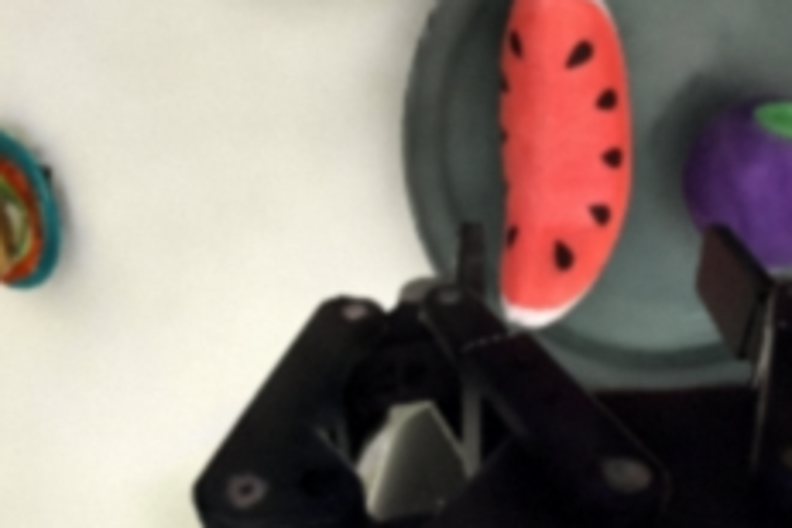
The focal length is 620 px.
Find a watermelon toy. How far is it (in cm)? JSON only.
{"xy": [543, 77], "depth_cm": 21.7}
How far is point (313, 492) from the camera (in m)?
0.076
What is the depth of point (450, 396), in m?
0.122
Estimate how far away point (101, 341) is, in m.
0.313
